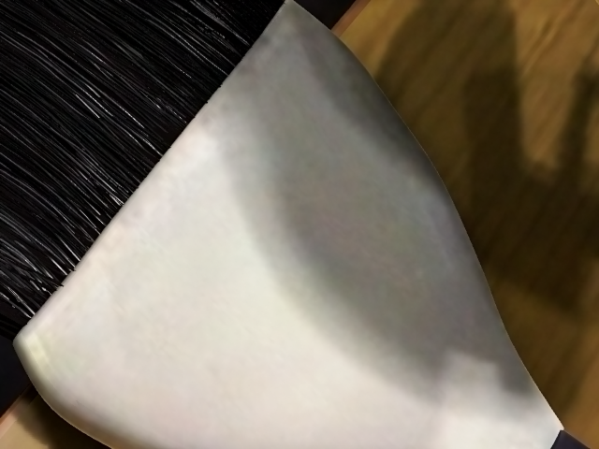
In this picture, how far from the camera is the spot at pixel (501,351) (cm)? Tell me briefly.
It's roughly 59.3 centimeters from the lens.
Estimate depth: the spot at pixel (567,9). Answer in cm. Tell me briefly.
I'd estimate 69.6 centimeters.
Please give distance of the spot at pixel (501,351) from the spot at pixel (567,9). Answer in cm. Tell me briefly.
Looks like 14.3 centimeters.
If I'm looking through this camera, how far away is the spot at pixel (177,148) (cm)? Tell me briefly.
It's 56.4 centimeters away.
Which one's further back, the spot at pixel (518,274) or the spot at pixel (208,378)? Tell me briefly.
I'd go with the spot at pixel (518,274).
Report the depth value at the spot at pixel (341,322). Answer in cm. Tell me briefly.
Estimated at 57.1 centimeters.
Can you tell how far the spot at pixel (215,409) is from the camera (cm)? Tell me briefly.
About 54.4 centimeters.
